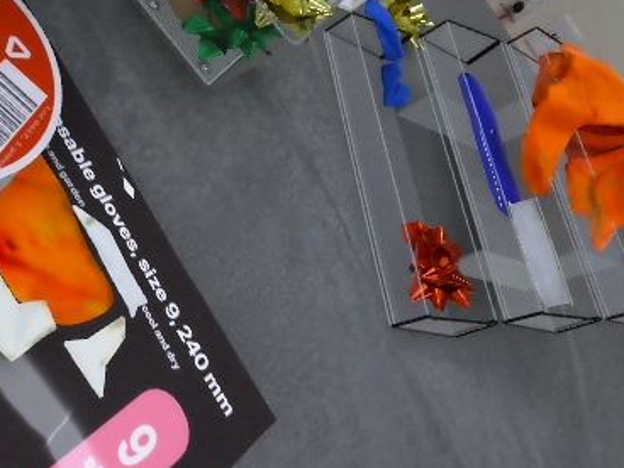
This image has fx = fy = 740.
Looking at this photo, what's the depth of point (443, 375)?
Approximately 21 inches
checking depth order, the gold bow at pixel (300, 0) or the black glove box at pixel (17, 358) nearer the camera?
The black glove box
From this vantage point, how far off is the crumpled orange material at pixel (609, 102)?
Approximately 24 inches
Estimate how far from the lens point (43, 197) is.
Approximately 11 inches
